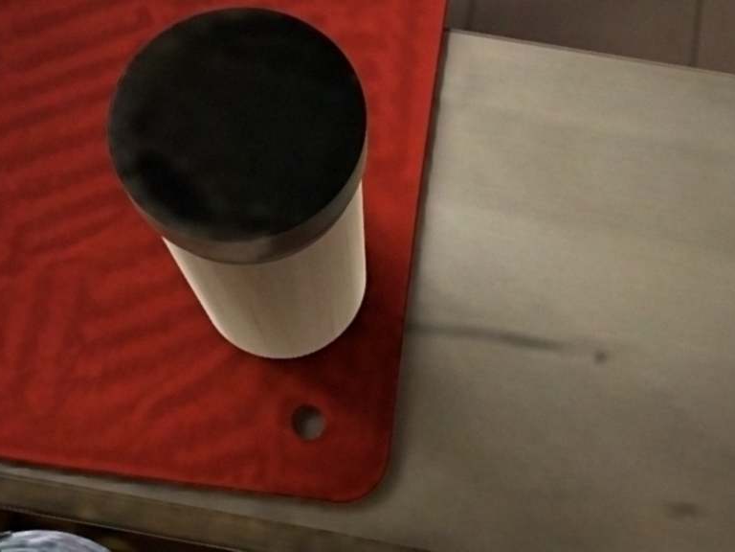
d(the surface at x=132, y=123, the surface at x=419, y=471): 13.5 cm
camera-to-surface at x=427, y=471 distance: 28.0 cm
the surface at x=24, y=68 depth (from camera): 31.3 cm
